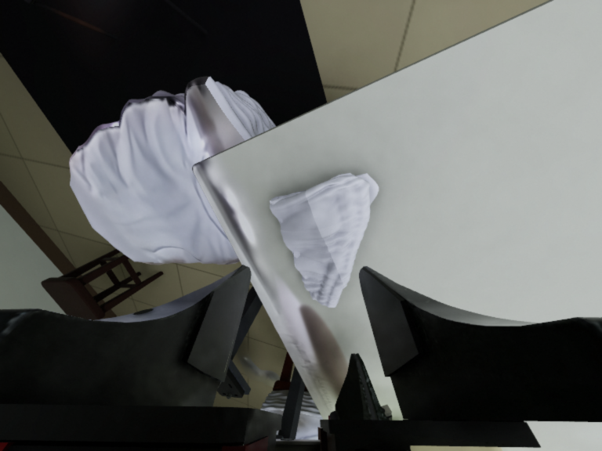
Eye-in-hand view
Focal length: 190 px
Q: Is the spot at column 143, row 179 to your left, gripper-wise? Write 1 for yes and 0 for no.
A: 1
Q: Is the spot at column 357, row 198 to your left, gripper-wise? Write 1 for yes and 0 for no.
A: 0
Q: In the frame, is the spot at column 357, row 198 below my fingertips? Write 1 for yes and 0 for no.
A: 0
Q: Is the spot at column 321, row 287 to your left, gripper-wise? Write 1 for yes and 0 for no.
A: 0
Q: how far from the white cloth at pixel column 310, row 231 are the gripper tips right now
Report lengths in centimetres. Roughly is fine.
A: 6 cm
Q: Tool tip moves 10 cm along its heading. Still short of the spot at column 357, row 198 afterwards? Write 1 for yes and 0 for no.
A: 0
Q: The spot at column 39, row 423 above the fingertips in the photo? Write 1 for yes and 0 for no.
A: 0
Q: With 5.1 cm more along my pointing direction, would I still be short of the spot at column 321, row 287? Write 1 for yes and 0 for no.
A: 0
